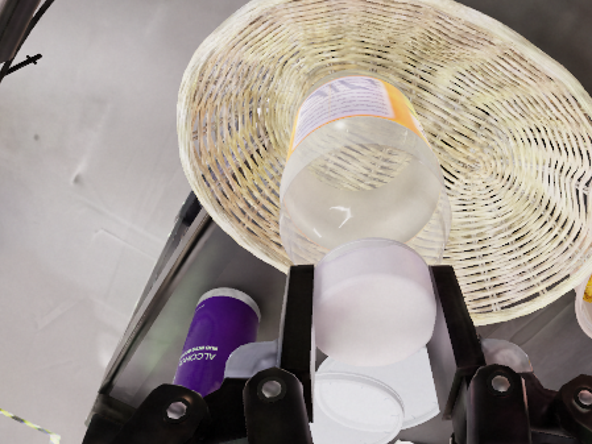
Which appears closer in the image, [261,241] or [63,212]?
[261,241]

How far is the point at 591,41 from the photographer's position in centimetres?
22.8

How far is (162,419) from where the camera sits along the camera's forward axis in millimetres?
85

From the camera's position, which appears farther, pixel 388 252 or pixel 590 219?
pixel 590 219

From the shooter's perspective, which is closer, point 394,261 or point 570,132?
point 394,261

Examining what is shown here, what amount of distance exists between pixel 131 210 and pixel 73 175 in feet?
0.632

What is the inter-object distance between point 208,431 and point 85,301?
1576 millimetres

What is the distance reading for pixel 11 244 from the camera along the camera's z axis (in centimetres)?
139.2

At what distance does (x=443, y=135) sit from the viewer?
255 millimetres

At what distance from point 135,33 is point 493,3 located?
3.267 ft

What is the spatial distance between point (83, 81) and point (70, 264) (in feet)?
1.963

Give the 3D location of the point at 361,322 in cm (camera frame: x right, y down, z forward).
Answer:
(1.7, 2.5, 12.0)

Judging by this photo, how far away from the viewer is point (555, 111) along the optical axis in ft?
0.695

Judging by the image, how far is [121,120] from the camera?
1156 millimetres

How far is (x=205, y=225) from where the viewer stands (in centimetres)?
30.9

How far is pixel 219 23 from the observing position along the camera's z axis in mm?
1018

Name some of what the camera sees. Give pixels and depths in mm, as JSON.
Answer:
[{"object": "bottle", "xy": [335, 171], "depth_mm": 144}, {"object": "beige woven basket", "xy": [388, 1], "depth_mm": 185}]

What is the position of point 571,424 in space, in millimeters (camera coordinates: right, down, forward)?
(55, 40, 80)
